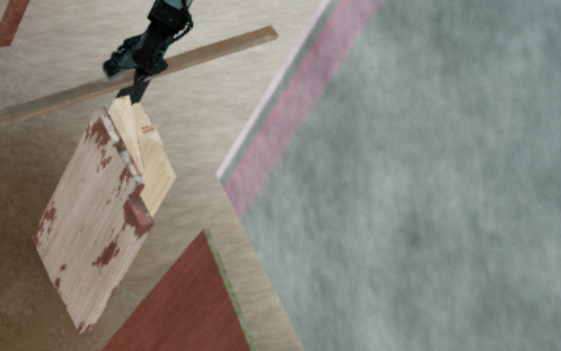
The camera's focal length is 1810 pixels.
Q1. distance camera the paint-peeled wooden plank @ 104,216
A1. roughly 434 cm

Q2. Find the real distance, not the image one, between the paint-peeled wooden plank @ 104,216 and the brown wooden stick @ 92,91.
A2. roughly 36 cm

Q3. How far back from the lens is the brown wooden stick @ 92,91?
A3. roughly 413 cm

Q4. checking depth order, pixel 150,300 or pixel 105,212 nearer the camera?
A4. pixel 150,300

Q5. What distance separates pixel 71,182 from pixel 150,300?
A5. roughly 81 cm

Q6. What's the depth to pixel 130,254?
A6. roughly 431 cm

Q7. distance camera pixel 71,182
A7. roughly 444 cm

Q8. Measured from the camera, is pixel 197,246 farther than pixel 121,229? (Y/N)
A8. N

